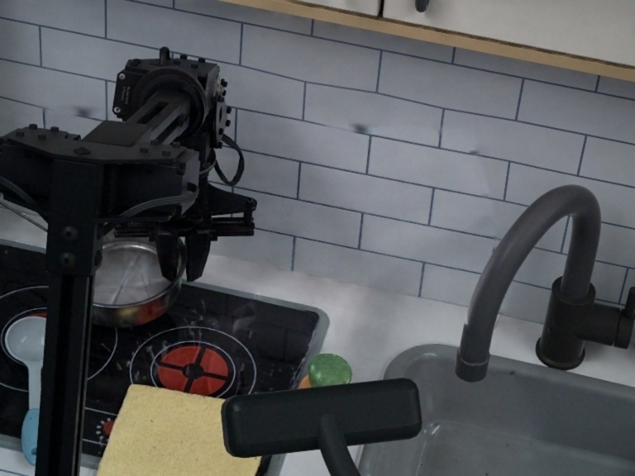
- In the actual world, the point at (303, 372) is how far from the point at (202, 372) (m)?
- about 0.07m
- Estimate the camera's range to the point at (202, 372). Measure in m.
- about 1.35m
- Along the viewing direction, how far away is the point at (231, 137) (m)?
- about 1.37m
- Need depth of the point at (250, 10) from the camera. Measure in m.
- about 1.29m
- Is the gap between the camera and the point at (259, 466) smaller than 1.8m? Reply YES or NO.
- YES
